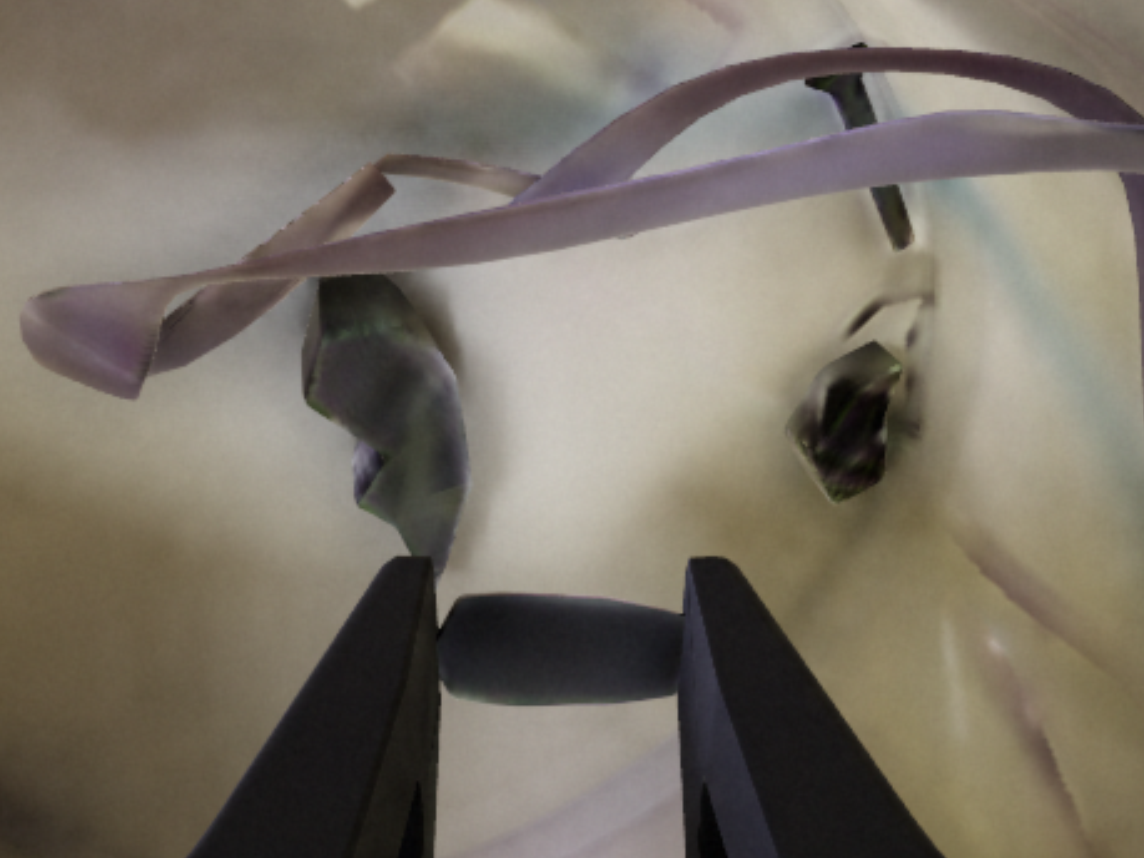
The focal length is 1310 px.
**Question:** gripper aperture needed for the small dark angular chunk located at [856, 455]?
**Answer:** 0.6 in.

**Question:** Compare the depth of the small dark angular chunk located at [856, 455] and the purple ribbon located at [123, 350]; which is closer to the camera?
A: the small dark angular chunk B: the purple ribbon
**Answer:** B

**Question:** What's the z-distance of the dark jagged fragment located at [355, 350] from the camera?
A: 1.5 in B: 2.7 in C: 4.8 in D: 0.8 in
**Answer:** C

